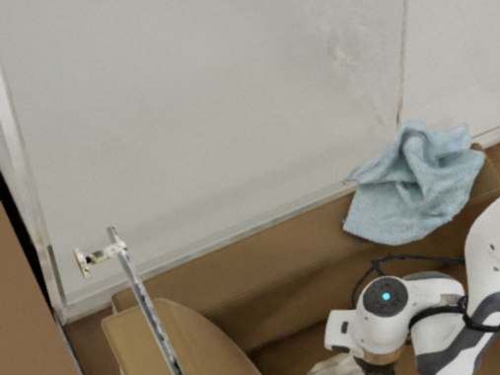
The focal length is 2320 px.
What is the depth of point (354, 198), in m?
3.97
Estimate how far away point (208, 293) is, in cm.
391.2
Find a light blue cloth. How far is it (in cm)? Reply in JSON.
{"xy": [401, 206], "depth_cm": 396.0}
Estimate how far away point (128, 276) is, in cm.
347.3
